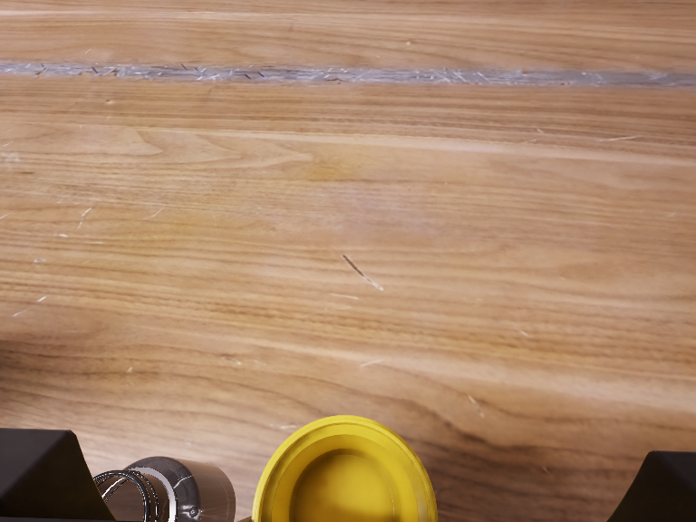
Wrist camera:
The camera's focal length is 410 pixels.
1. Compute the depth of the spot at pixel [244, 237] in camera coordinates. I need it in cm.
about 30.0 centimeters
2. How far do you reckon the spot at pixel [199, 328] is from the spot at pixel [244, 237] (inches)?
about 2.8 inches
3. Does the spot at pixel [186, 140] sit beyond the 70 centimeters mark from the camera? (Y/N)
N
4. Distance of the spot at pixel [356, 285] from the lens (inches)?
about 10.8 inches
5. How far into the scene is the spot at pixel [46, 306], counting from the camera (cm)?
about 28.8 centimeters
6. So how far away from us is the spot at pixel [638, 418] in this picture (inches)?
about 8.7 inches
